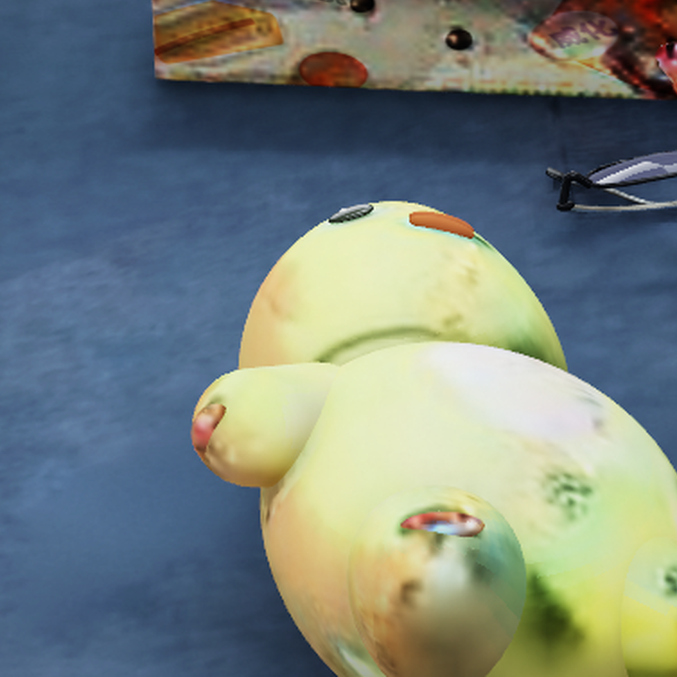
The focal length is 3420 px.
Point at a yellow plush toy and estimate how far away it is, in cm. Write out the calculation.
Pixel: (435, 455)
Edges: (296, 623), (590, 384)
Size in pixels = sqrt((590 - 296)^2 + (623 - 384)^2) = 379 px
Actual size ≈ 10.5 cm
Depth = focal length * actual size / size in pixels = 3420 * 10.5 / 379 = 94.7 cm
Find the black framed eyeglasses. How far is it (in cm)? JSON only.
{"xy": [625, 176], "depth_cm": 117.0}
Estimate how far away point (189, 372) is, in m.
1.12
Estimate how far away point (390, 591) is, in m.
0.88
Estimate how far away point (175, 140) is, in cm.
124.4
